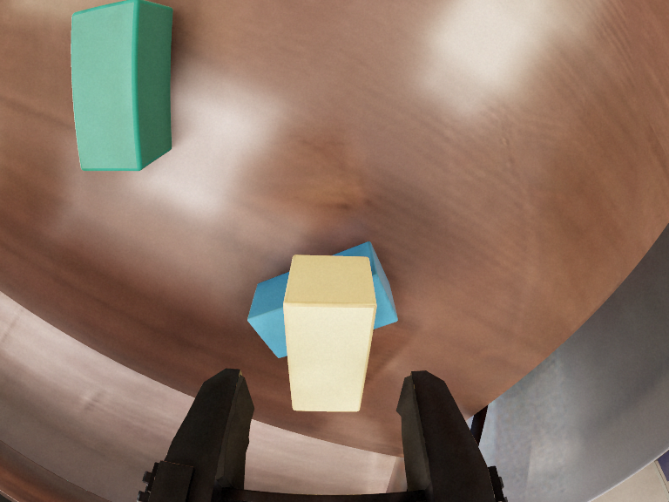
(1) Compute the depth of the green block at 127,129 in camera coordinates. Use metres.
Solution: Approximately 0.093 m.
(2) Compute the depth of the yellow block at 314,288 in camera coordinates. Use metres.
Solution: Approximately 0.106 m.
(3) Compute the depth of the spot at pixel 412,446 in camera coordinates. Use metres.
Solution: Approximately 0.084 m.
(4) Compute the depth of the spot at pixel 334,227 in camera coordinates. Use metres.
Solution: Approximately 0.147 m.
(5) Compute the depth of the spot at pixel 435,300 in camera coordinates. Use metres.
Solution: Approximately 0.170 m.
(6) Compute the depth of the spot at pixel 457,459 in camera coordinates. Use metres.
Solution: Approximately 0.070 m.
